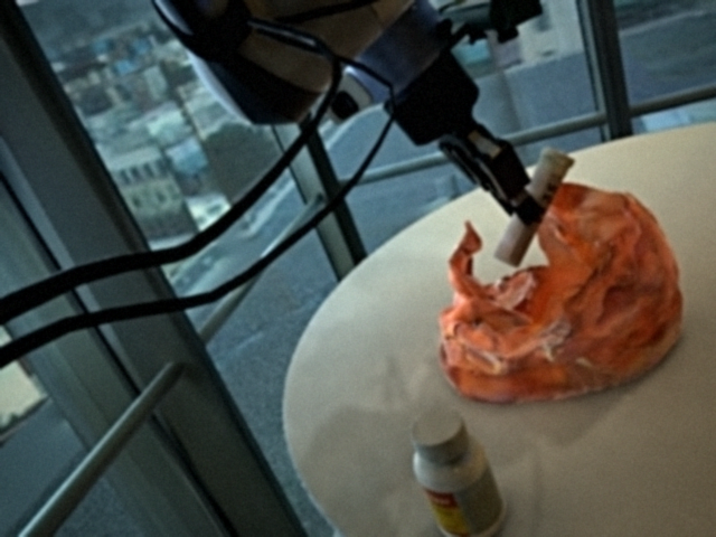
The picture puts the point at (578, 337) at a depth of 48.7 centimeters.
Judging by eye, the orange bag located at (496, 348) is 49.5 centimeters from the camera.
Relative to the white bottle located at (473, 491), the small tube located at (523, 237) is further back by 14.6 centimeters.
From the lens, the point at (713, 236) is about 68.6 centimeters away.
